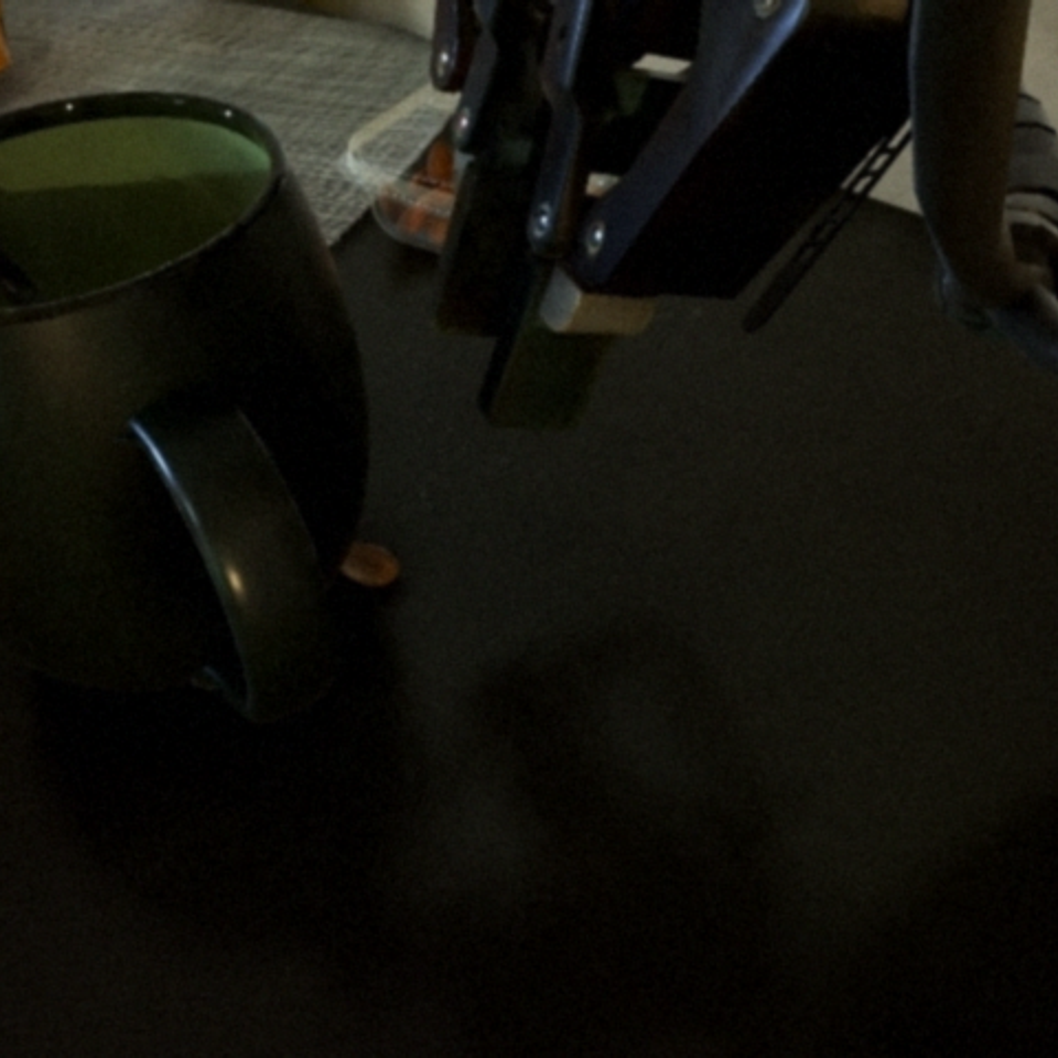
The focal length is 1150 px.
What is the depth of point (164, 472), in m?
0.189
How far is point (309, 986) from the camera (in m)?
0.216
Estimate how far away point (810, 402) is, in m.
0.332
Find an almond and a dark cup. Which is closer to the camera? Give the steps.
Almond: at (360, 563), depth ≈ 28.7 cm
Dark cup: at (170, 455), depth ≈ 18.9 cm
Comparison: 18.9 < 28.7
Closer: dark cup
